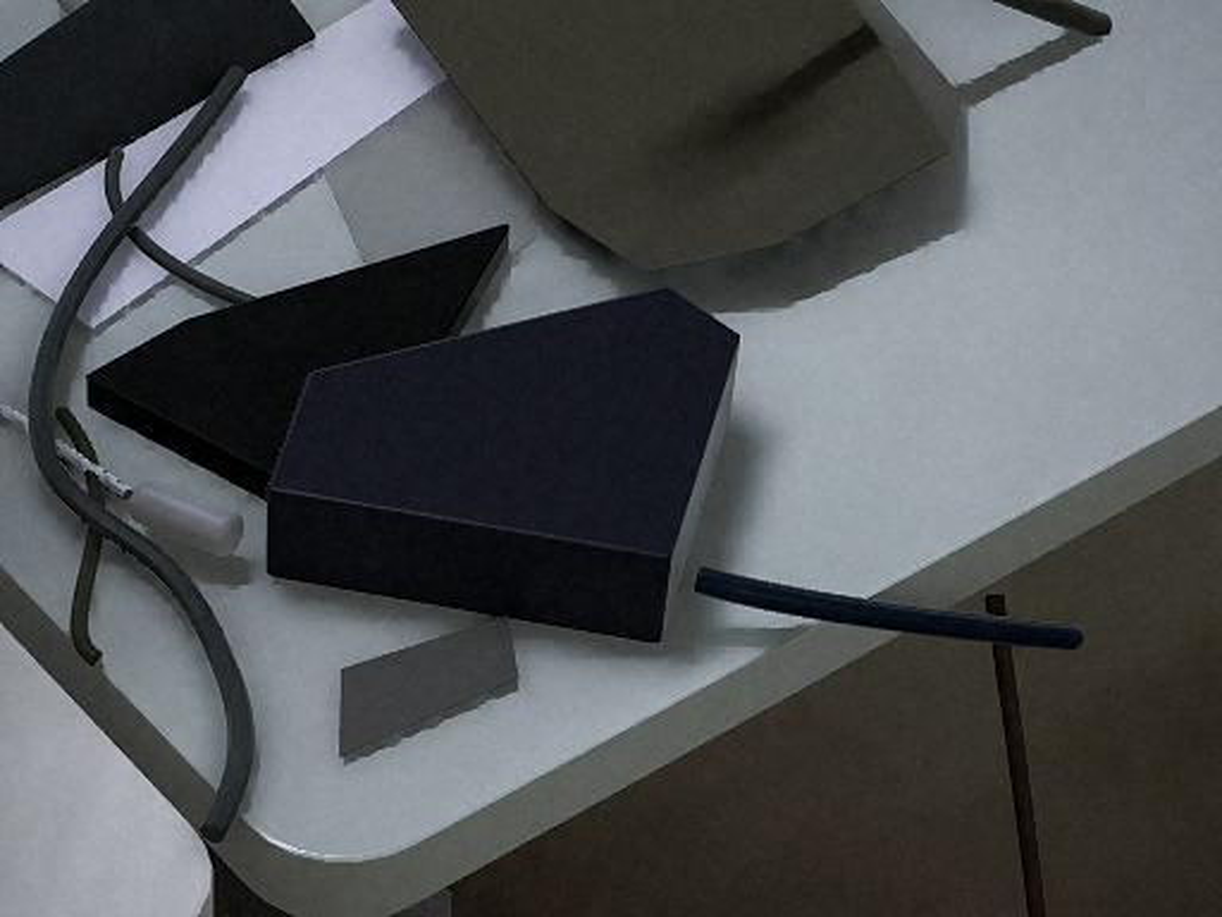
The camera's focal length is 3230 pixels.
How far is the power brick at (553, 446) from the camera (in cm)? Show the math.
Real span ≈ 11.9 cm
Opposite edges: (298, 402), (713, 474)
Span in the image = √((713 − 298)² + (474 − 402)²) = 421 px
Distance = focal length × real span / span in the image = 3230 × 11.9 / 421 = 91.3 cm
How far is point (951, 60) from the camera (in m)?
1.13
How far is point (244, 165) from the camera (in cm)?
104.4
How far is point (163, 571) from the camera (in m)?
0.89
